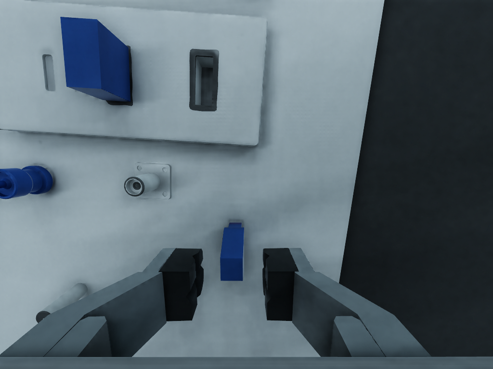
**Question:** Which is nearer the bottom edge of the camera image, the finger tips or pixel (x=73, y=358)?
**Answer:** Pixel (x=73, y=358)

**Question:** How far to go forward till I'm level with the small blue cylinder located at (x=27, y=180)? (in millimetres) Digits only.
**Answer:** 12

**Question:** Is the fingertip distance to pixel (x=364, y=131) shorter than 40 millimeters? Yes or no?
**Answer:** No

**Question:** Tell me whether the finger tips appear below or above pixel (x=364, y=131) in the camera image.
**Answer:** Below

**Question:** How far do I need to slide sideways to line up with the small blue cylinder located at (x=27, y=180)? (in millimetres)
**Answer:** left 92

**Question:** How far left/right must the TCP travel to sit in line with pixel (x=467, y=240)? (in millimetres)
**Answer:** right 131

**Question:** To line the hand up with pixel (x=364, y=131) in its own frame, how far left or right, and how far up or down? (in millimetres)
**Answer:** right 66, up 55

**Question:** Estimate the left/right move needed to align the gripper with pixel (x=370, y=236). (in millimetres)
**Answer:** right 75

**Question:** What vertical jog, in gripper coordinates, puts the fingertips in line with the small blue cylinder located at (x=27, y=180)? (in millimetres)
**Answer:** up 32

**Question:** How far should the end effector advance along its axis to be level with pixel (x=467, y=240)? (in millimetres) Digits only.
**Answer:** 28

